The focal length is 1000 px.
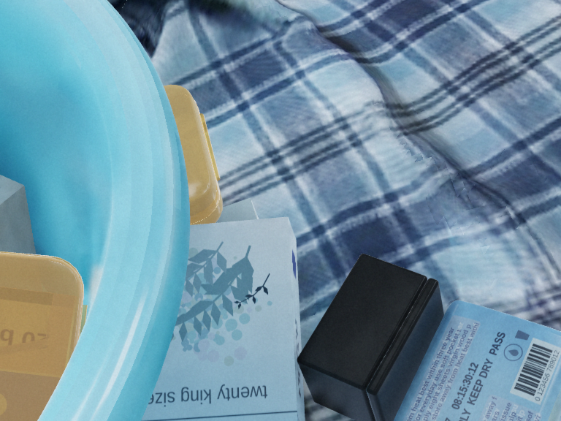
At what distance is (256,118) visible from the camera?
0.413m

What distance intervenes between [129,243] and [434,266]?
0.475ft

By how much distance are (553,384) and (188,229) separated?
12.2 centimetres

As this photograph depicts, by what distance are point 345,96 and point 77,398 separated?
22.6 centimetres

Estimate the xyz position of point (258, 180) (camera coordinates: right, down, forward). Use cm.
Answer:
(-0.9, -1.2, 39.3)

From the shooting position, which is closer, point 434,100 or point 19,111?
point 19,111

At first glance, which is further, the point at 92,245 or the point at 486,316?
the point at 486,316

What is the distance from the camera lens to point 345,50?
42.4 cm

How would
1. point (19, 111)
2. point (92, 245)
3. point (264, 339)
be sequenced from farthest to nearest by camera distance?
point (19, 111) > point (264, 339) > point (92, 245)

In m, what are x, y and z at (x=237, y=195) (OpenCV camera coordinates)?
(-0.017, -0.006, 0.391)

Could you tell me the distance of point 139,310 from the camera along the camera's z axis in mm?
226

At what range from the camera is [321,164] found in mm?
391

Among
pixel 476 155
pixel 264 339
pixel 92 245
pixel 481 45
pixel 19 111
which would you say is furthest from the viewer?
pixel 481 45

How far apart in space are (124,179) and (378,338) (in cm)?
9.9

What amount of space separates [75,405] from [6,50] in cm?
15.6

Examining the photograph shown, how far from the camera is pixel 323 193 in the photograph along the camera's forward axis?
1.254 ft

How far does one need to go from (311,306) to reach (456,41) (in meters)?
0.136

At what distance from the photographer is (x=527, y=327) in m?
0.309

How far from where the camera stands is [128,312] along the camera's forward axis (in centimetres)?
22.5

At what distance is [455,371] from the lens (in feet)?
1.000

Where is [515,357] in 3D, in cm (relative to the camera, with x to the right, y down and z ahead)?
(7.1, 4.5, 30.3)

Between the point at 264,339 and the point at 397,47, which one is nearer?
the point at 264,339

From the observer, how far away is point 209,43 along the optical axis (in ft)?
1.443
